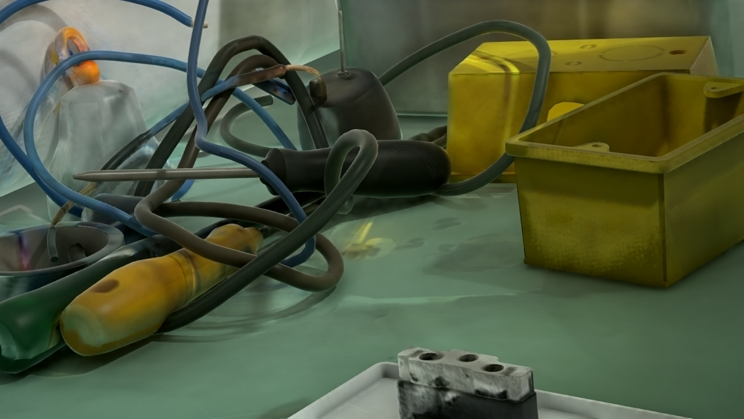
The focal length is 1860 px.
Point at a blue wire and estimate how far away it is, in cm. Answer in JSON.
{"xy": [264, 173], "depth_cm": 64.1}
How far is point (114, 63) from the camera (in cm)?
79.5
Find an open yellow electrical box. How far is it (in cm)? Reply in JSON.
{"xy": [660, 190], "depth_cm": 61.6}
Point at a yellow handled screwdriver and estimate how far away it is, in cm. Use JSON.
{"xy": [163, 288], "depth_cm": 62.2}
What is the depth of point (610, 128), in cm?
69.4
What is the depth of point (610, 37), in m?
0.810
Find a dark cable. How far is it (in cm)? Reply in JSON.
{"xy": [525, 34], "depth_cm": 75.8}
